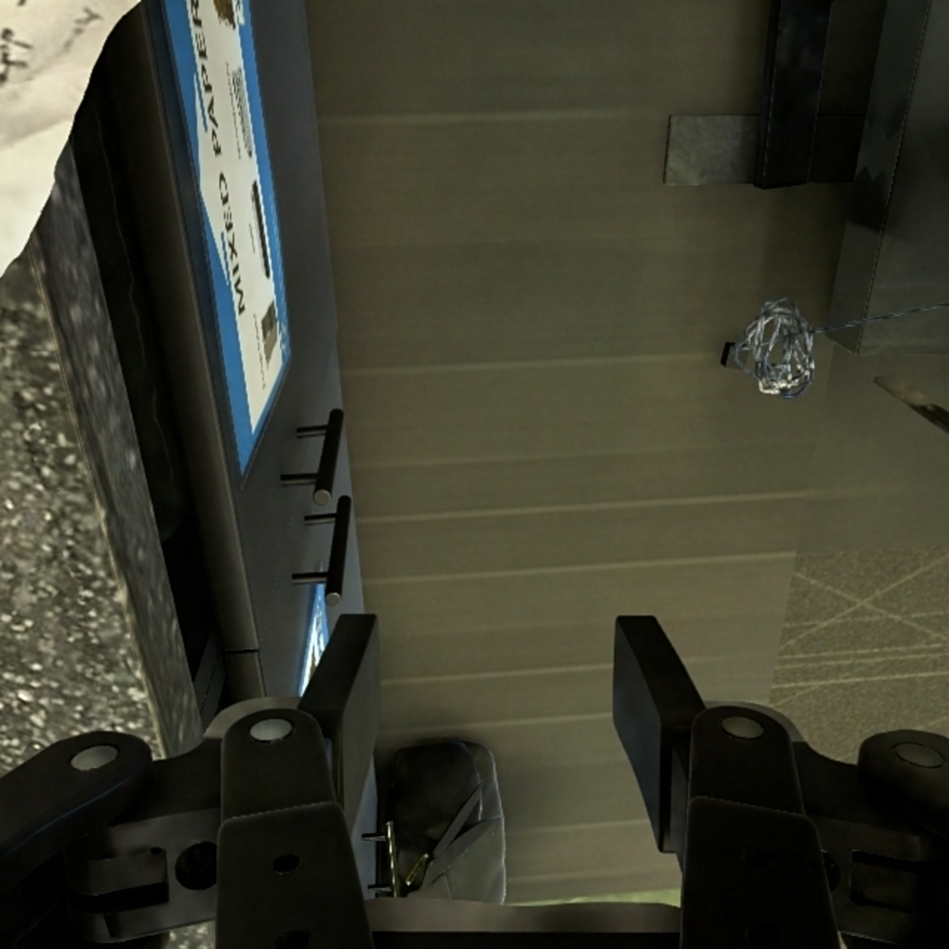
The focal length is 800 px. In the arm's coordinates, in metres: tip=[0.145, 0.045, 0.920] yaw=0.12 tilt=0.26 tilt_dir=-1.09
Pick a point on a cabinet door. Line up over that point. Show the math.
Cabinet door: pixel (215, 119)
Going straight down, the gripper lands at: (408, 168)
Gap right in the image ≈ -0.103 m
Gap up in the image ≈ 0.078 m
Image right, in the arm's axes = (cos(yaw), sin(yaw)) = (cos(0.12), sin(0.12)) = (0.993, 0.120)
Image up, in the arm's axes = (-sin(yaw), cos(yaw)) = (-0.120, 0.993)
Move = gap right × image right + gap up × image up = -0.103 × (0.993, 0.120) + 0.078 × (-0.120, 0.993) = (-0.112, 0.065) m
Target = tip + move = (0.145, 0.045) + (-0.112, 0.065) = (0.033, 0.110) m
Distance to move = √((-0.112)² + 0.065²) = 0.129 m
Lined up before the move (within 0.02 m)? 0.129 ≥ 0.02, so no
